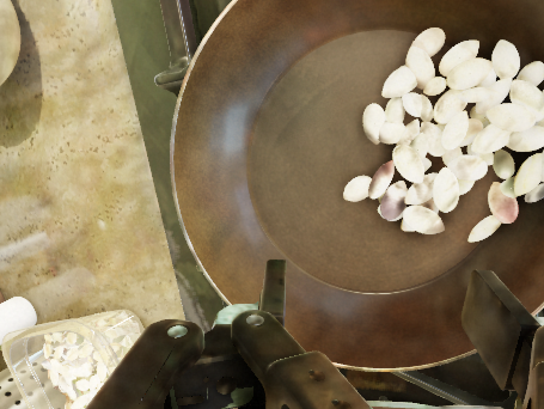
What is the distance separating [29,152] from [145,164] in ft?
0.433

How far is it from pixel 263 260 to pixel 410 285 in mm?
84

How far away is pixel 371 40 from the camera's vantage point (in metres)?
0.253

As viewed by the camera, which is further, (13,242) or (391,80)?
(13,242)

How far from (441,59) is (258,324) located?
19.1 centimetres

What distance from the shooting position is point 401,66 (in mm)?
252

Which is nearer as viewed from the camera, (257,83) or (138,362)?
(138,362)

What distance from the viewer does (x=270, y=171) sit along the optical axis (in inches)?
10.66

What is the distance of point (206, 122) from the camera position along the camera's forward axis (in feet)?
0.836

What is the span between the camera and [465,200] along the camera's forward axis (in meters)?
0.251

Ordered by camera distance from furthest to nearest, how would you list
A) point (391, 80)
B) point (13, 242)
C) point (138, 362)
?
1. point (13, 242)
2. point (391, 80)
3. point (138, 362)

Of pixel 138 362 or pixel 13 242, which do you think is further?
pixel 13 242

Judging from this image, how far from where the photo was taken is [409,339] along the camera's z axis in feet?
0.794

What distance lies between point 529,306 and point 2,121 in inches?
18.27

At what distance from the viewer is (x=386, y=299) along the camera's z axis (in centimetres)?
26.1

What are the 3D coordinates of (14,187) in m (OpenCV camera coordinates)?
(-0.253, -0.015, 0.484)

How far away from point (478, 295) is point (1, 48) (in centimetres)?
38.4

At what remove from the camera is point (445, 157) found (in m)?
0.248

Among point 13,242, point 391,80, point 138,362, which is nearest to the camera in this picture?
point 138,362

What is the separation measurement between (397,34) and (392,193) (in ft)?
0.263

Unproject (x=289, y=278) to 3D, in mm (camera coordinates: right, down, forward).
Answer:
(11, 43, 269)

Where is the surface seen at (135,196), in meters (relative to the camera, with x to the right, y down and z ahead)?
(-0.119, -0.005, 0.425)

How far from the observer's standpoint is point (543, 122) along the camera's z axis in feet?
0.746
